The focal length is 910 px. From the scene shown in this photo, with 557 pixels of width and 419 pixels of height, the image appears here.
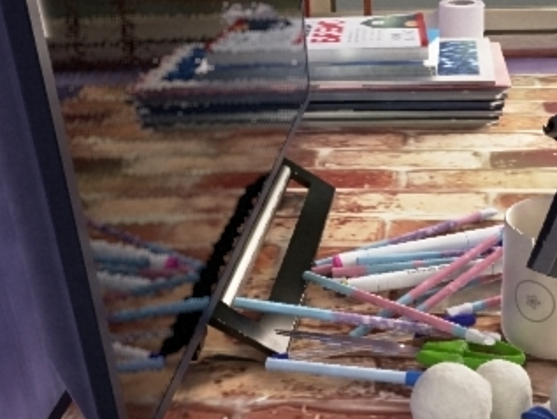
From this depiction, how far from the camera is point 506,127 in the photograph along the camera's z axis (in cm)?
102.0

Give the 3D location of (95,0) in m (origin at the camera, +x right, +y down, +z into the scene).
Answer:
(-0.080, -0.092, 0.431)

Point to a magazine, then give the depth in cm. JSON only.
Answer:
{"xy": [478, 57], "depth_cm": 110.3}

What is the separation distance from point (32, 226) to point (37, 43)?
0.093 m

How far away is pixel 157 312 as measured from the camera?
499 mm

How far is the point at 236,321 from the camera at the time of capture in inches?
24.36

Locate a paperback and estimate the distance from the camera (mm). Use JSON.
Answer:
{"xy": [375, 43], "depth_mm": 1053}

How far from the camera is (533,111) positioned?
41.96 inches

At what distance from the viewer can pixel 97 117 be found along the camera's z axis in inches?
16.85

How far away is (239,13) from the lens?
702 millimetres

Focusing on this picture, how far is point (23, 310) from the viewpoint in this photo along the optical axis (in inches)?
22.31

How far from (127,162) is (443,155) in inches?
21.58

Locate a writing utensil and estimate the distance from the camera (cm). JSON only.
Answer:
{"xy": [466, 331], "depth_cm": 57.9}

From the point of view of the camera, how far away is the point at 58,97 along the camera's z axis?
38.9 centimetres

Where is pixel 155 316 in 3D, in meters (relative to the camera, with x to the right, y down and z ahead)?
(-0.064, 0.057, 0.496)
